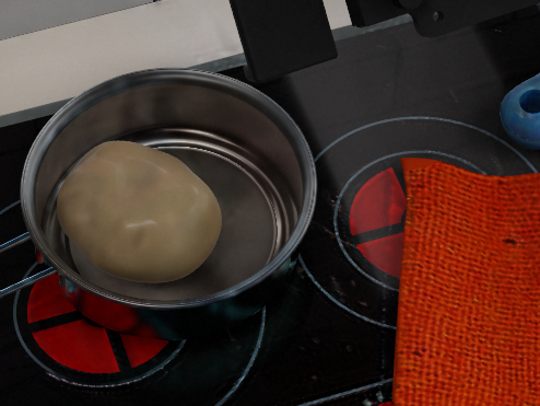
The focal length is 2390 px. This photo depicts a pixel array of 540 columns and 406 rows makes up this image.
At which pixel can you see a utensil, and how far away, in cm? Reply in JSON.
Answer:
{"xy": [539, 111], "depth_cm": 83.1}

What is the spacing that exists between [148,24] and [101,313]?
0.458 feet

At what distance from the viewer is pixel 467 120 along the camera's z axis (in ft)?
2.760

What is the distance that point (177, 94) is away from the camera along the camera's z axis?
0.821 metres

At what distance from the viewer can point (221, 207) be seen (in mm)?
817

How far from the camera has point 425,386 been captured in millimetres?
767

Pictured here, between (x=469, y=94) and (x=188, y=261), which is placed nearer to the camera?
(x=188, y=261)

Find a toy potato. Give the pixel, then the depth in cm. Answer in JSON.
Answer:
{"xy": [130, 206], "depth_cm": 77.1}

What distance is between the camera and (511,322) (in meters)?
0.785

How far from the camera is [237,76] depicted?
2.800 feet

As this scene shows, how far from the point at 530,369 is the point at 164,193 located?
0.132m

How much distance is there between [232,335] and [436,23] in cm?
26.9

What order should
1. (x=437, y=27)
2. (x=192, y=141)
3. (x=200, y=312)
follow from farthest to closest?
(x=192, y=141) > (x=200, y=312) > (x=437, y=27)

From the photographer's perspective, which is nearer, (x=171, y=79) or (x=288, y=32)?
(x=288, y=32)

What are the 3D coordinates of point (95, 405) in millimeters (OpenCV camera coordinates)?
(-56, 65, 771)

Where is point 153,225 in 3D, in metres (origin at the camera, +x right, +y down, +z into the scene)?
(-0.037, 0.007, 0.768)

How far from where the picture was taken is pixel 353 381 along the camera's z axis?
776 millimetres

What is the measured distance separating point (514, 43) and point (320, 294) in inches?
5.17

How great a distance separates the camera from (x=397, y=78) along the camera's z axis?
0.853 metres
